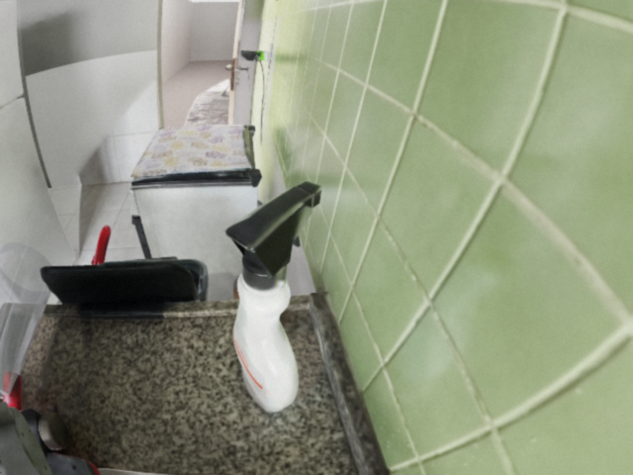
how far away is the dark grey bar located at column 135, row 221 from the camera in this shot -> 917 mm
how far past the white spray bottle located at column 261, row 352 is the floral cloth located at column 178, row 157, depth-wise -> 688 mm
Looking at this photo, what's the depth of the black rounded panel located at column 107, row 281? -> 337 mm
How far away does pixel column 268, row 247 sit from the point where this was shot? -> 180 mm
Pixel column 168, row 157 closer than pixel column 110, row 290? -> no
How far away does pixel column 141, row 271 sit from the point where this was shot? -> 339 mm
How far off is pixel column 218, row 156 from whoever took this picture? -> 967 mm
